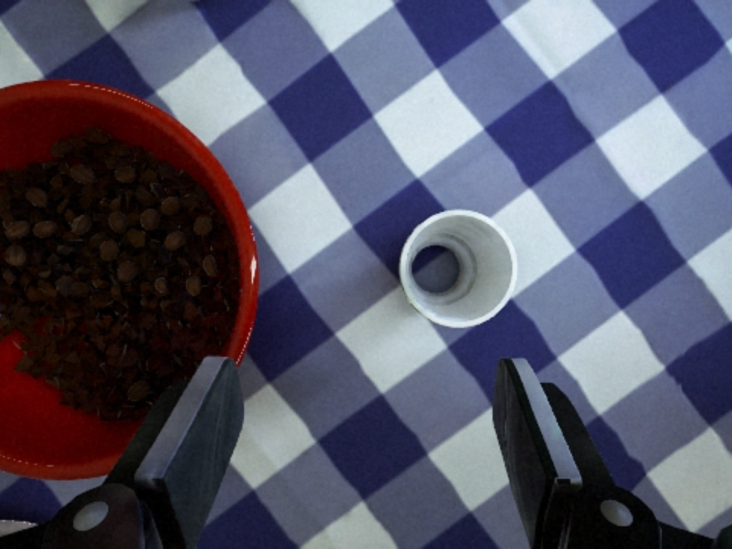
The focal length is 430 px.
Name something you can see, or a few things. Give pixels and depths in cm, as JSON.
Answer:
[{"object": "white cup", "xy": [485, 241], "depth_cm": 18.2}]

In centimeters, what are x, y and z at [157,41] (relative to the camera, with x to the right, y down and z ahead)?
(-11.1, -12.4, 23.6)

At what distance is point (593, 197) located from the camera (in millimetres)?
228

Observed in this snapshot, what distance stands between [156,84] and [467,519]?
0.942 ft

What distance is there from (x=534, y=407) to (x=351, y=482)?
175 millimetres

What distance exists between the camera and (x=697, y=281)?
8.90 inches

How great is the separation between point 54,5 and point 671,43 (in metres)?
0.331

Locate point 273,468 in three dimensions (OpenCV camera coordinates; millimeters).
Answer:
(-49, 105, 236)

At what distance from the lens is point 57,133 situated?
204 millimetres

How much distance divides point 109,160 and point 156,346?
92 millimetres

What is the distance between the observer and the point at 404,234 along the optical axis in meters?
0.232

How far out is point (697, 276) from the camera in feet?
0.742

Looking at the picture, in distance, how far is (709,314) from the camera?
226 millimetres

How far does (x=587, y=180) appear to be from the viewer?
22.8cm

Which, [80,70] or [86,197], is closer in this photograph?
[86,197]

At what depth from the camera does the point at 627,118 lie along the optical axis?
8.93 inches
